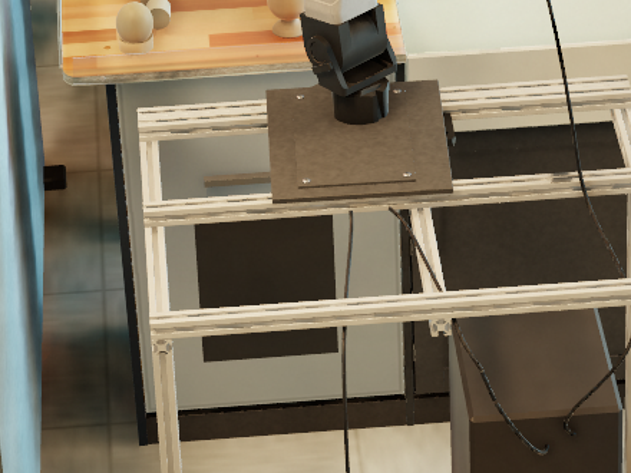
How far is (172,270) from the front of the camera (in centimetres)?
417.7

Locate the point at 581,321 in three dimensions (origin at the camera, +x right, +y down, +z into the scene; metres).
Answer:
(0.285, 0.091, 3.735)

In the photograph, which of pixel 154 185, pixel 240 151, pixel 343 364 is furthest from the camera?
pixel 240 151

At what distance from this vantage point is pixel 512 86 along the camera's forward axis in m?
3.834

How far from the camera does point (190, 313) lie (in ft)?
11.408

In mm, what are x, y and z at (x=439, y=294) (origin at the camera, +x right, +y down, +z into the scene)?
(124, 58, 3488)

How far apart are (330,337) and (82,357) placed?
0.397 meters

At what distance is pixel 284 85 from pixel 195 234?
0.227 meters

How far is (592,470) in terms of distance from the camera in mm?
3639

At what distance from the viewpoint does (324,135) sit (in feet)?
12.265

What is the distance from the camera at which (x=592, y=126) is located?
410.8cm

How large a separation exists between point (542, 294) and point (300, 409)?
0.870 m

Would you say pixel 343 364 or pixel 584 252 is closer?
pixel 343 364

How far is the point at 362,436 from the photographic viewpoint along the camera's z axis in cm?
431.2

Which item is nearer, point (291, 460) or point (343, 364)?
point (343, 364)

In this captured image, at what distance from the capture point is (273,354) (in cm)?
425.2

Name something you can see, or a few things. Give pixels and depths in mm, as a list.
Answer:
- beige ball [131, 17]: 4020 mm

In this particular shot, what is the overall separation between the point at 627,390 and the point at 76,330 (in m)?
0.933
